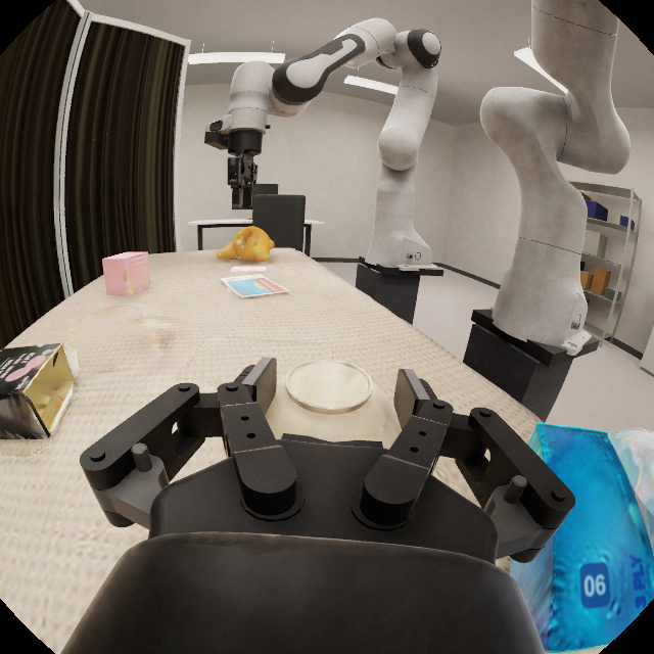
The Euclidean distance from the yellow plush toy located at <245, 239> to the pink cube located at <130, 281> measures 36 cm.
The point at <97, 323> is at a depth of 34 cm.
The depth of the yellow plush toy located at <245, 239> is 75 cm.
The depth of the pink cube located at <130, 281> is 45 cm.
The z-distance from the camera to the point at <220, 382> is 25 cm.
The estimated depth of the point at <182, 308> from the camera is 42 cm.
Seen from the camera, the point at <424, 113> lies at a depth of 61 cm.
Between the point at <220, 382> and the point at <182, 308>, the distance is 23 cm.
